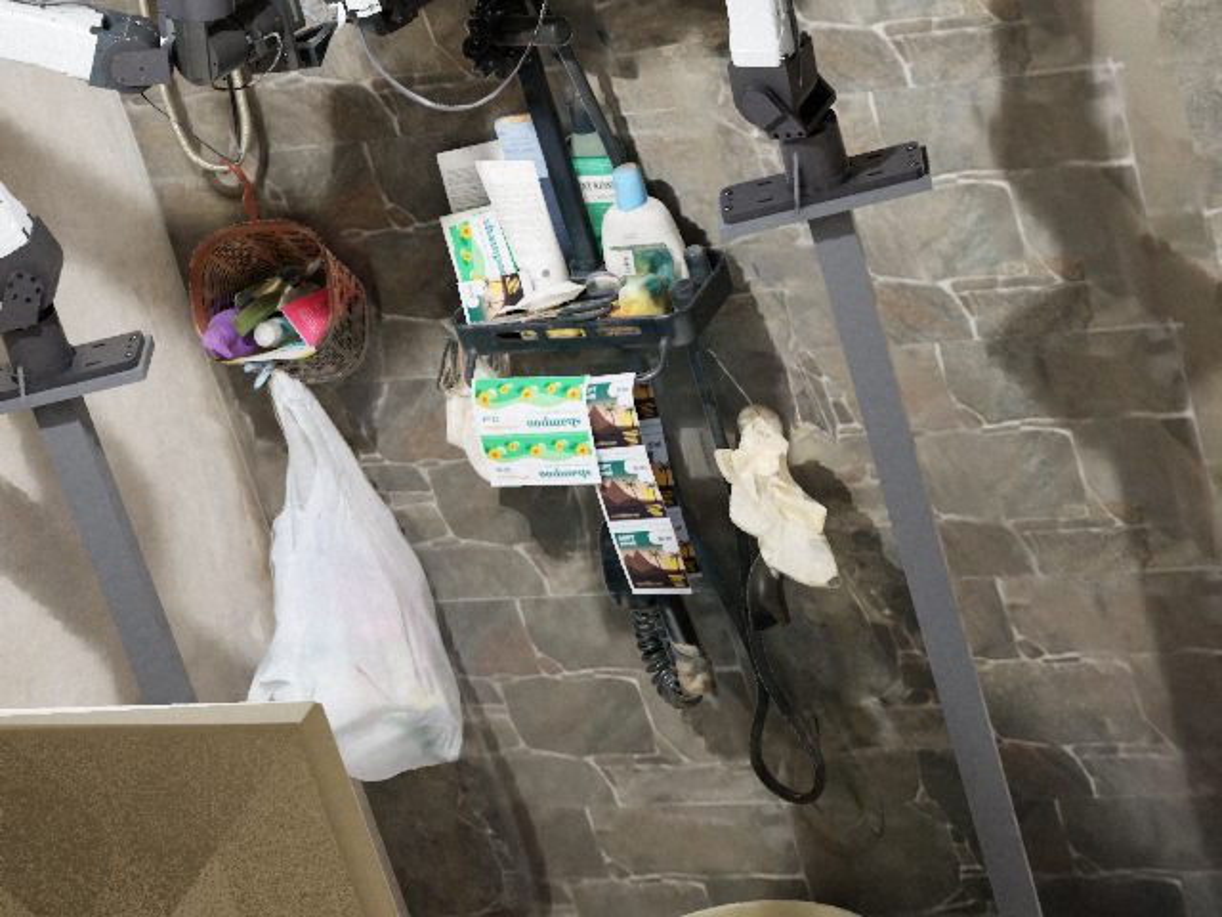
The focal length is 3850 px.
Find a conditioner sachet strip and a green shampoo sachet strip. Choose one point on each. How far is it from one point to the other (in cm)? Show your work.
Conditioner sachet strip: pixel (627, 419), depth ≈ 405.8 cm
Green shampoo sachet strip: pixel (518, 451), depth ≈ 412.8 cm
Gap in the image plane ≈ 12.1 cm
Depth gap = 412.8 − 405.8 = 7.0 cm
Straight-line distance = √(gap in the image plane² + depth gap²) = √(12.1² + 7.0²) = 14.0 cm
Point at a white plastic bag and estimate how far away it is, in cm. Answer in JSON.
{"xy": [323, 553], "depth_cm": 430.0}
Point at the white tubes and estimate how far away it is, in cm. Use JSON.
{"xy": [518, 205], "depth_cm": 412.7}
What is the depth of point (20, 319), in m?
3.778
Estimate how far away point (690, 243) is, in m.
4.166
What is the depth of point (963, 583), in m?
4.272
